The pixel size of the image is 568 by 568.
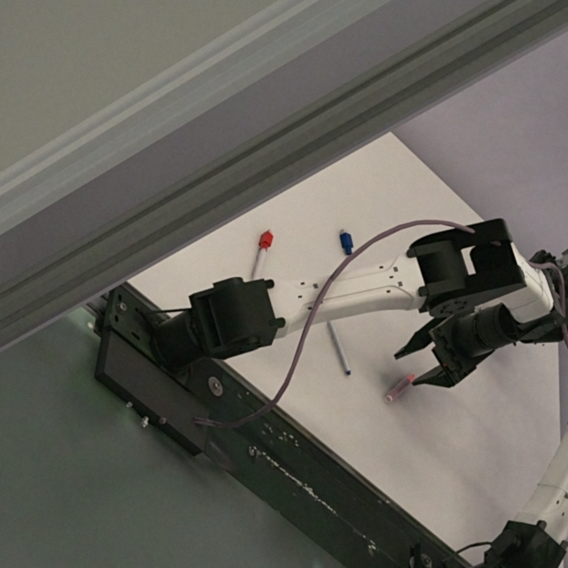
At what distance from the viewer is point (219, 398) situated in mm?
2849

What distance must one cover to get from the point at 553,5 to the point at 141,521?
2.951 feet

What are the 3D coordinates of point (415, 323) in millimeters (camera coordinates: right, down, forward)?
(196, 58, 3383)

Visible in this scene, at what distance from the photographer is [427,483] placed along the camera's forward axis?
10.535ft

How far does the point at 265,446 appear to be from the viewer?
293.1 centimetres

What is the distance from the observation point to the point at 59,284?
2.351m

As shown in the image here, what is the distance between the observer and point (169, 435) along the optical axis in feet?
9.075

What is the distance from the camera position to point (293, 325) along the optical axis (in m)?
2.767

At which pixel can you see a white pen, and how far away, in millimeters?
(331, 328), 3172 millimeters

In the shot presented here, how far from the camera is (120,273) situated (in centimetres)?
233.1

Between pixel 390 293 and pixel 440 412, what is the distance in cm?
57.8

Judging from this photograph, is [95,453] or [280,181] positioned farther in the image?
[95,453]

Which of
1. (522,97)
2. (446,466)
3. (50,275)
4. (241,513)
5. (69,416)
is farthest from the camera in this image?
(522,97)

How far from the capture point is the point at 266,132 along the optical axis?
2.222 m

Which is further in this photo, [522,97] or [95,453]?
[522,97]

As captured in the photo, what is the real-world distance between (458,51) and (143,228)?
392 mm

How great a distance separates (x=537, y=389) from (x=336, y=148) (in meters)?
1.494

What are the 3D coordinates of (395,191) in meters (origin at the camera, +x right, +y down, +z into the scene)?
(0.173, -0.143, 3.511)
